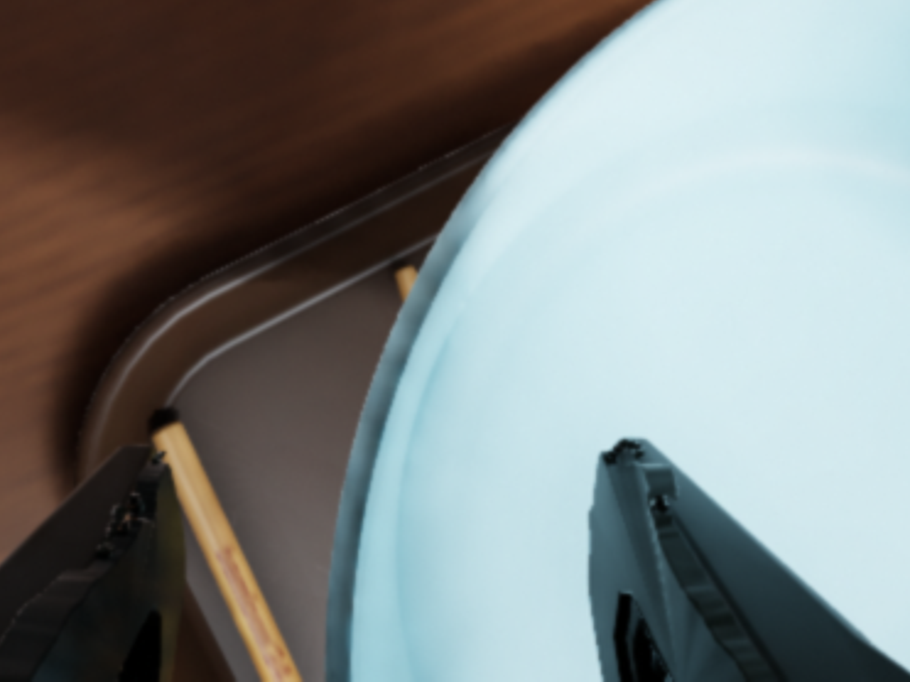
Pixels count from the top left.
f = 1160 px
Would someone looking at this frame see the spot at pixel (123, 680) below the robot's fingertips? Yes.
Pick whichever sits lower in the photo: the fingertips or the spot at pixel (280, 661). In the photo, the spot at pixel (280, 661) appears lower than the fingertips.
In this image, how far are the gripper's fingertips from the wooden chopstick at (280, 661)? 0.168 m from the fingertips.
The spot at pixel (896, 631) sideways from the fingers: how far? Something like 0.059 m right.
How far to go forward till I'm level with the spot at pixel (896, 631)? 0.019 m from the fingertips.
